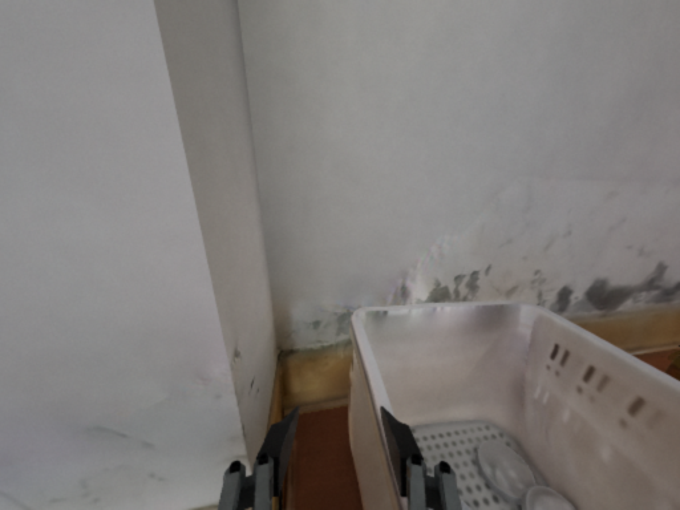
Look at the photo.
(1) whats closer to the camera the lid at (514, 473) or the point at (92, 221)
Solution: The point at (92, 221)
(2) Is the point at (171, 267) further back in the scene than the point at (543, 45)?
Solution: No
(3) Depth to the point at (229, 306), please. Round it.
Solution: 22cm
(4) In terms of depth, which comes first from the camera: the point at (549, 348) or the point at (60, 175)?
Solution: The point at (60, 175)
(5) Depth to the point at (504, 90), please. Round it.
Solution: 40cm
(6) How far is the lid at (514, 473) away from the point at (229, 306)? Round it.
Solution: 57cm
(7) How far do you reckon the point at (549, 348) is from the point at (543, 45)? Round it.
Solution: 52cm
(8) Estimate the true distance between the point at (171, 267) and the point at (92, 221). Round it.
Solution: 6cm
